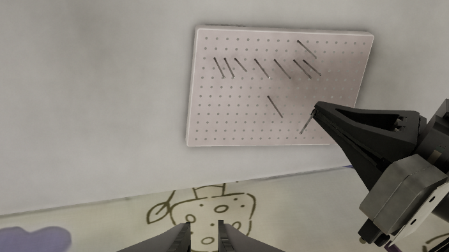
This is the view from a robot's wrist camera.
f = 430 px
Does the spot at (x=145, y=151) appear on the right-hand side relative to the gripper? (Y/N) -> N
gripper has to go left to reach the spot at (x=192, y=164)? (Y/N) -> Y
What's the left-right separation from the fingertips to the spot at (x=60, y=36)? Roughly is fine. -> Left 0.13 m
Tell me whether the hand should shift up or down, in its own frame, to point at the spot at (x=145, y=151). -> Down
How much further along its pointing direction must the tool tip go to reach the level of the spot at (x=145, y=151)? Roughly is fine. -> Roughly 0.25 m
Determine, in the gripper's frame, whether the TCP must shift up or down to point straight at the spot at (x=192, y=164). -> Down
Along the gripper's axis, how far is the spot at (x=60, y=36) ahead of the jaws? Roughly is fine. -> Roughly 0.21 m
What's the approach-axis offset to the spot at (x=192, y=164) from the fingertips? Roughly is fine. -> Roughly 0.26 m
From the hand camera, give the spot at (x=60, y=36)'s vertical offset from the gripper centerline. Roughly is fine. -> Up 0.07 m
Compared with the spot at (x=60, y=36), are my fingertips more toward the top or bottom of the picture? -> Bottom
